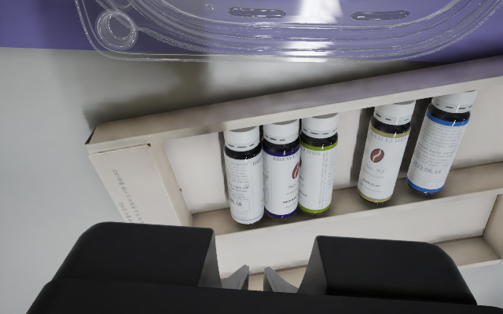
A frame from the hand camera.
Does a 5 cm opening suffice to grasp the white bottle at (251, 164) across its width? Write 1 for yes and 0 for no.
=> 1
the depth at the white bottle at (251, 164)? A rough figure will do.
=> 21 cm
